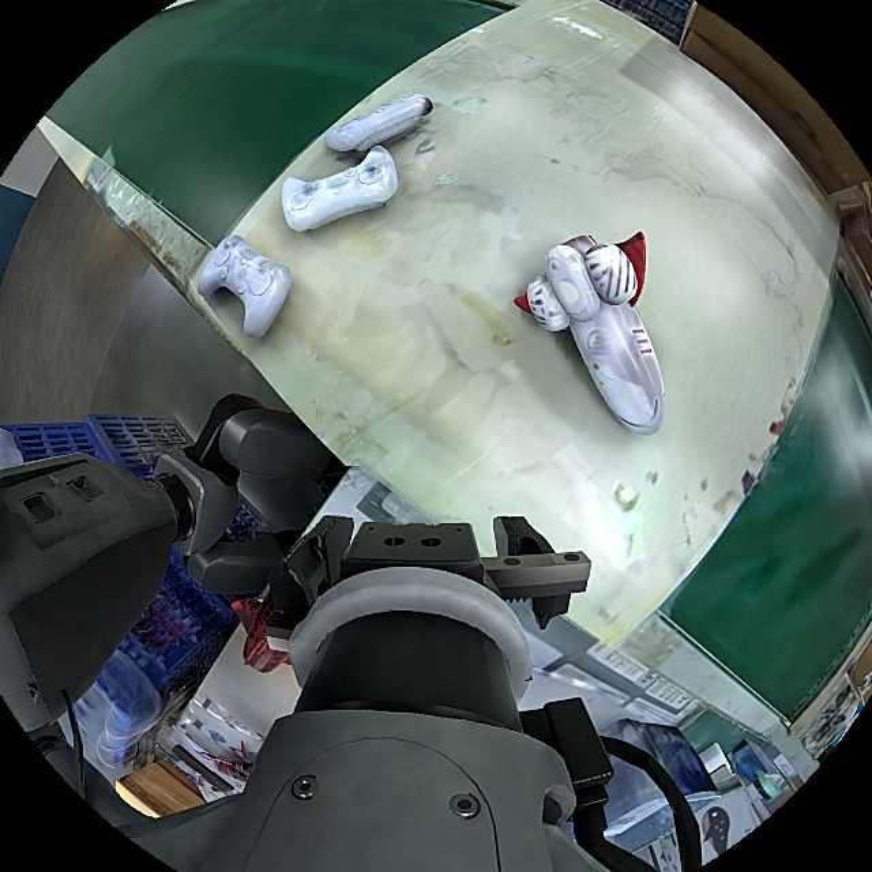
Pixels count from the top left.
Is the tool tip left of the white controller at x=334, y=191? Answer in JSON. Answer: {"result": false}
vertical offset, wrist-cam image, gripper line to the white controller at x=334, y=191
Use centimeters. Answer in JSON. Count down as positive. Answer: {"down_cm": -24.9}
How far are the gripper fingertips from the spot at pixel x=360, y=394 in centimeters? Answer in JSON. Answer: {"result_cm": 13.9}
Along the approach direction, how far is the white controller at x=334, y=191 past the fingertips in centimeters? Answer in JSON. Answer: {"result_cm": 8.6}
